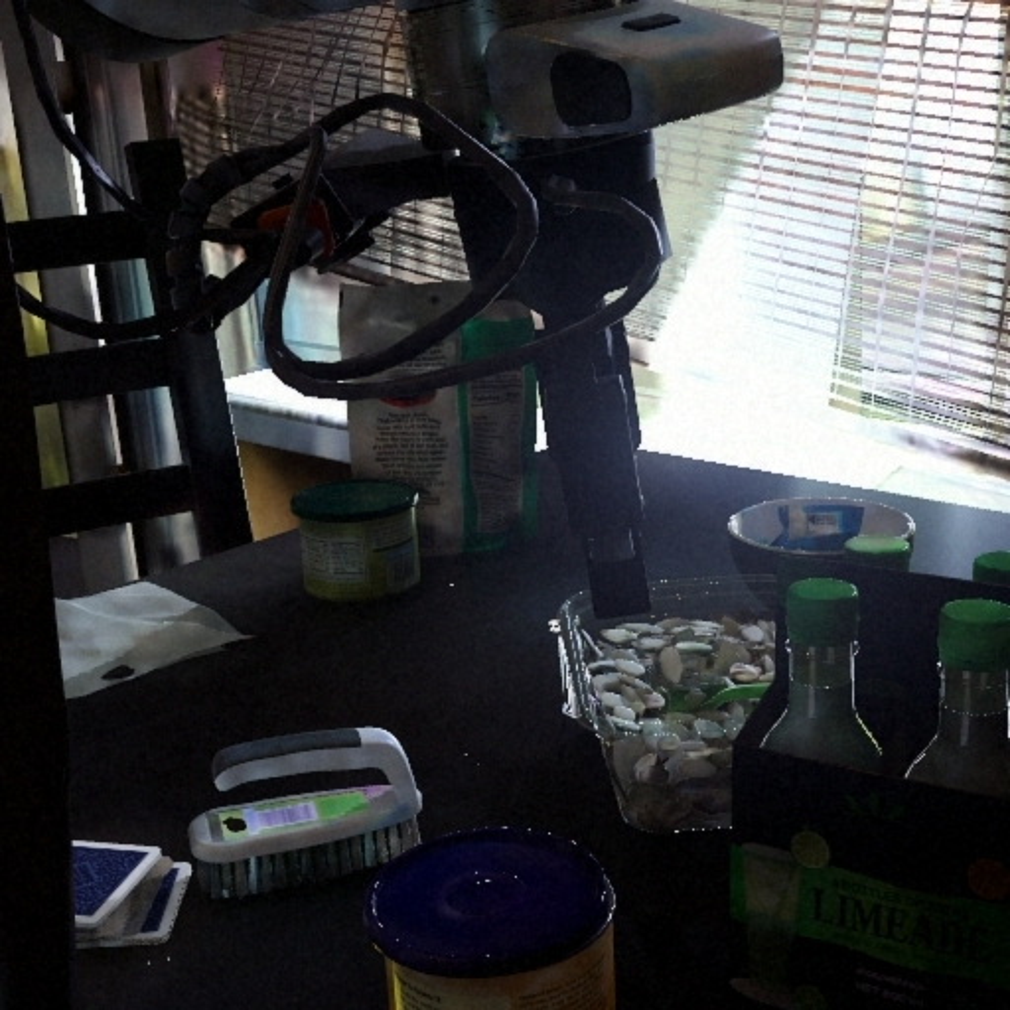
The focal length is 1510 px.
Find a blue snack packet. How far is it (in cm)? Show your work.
Pixel: (813, 521)
Edges: (783, 527), (859, 527)
Size in the image = 859 - 783 = 76 px
Physical size: about 4.4 cm
Depth = focal length * physical size / size in the image = 1510 * 4.4 / 76 = 87.4 cm
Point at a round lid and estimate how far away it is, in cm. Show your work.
Pixel: (541, 896)
Edges: (362, 903), (609, 903)
Size in the image = 609 - 362 = 247 px
Physical size: about 8.9 cm
Depth = focal length * physical size / size in the image = 1510 * 8.9 / 247 = 54.4 cm
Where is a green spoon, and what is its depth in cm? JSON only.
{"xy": [681, 707], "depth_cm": 77.8}
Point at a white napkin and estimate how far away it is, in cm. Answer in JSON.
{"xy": [143, 626], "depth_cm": 99.5}
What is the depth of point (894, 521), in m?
0.959
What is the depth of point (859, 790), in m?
0.528
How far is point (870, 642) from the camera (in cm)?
56.9
